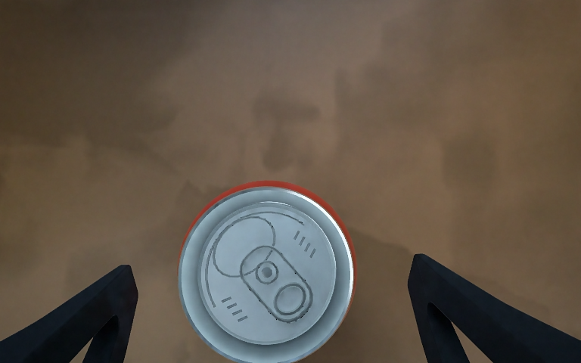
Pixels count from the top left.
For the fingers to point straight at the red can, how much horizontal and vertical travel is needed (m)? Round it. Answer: Right by 0.00 m, up by 0.01 m
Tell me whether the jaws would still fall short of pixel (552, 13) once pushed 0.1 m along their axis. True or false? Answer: True
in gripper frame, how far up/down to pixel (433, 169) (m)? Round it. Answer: Down by 0.03 m
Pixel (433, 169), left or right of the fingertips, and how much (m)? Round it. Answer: Right by 0.11 m
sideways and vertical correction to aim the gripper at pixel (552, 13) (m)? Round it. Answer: Right by 0.21 m, up by 0.06 m
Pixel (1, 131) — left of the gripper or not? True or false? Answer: True
